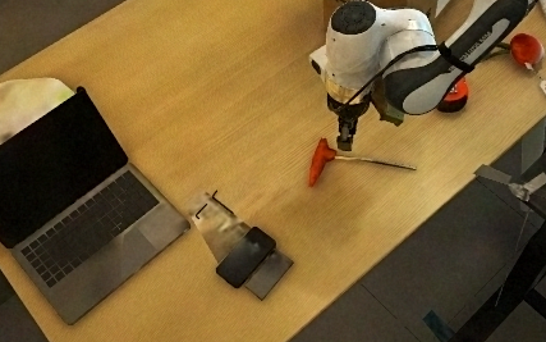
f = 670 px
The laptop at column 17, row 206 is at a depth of one hundred thirty-one centimetres.
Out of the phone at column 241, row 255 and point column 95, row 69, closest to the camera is the phone at column 241, row 255.
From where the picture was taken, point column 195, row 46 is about one hundred fifty-eight centimetres away.
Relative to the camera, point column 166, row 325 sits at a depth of one hundred twenty-six centimetres.
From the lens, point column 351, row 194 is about one hundred thirty-six centimetres away.
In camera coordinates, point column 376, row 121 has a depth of one hundred forty-four centimetres.
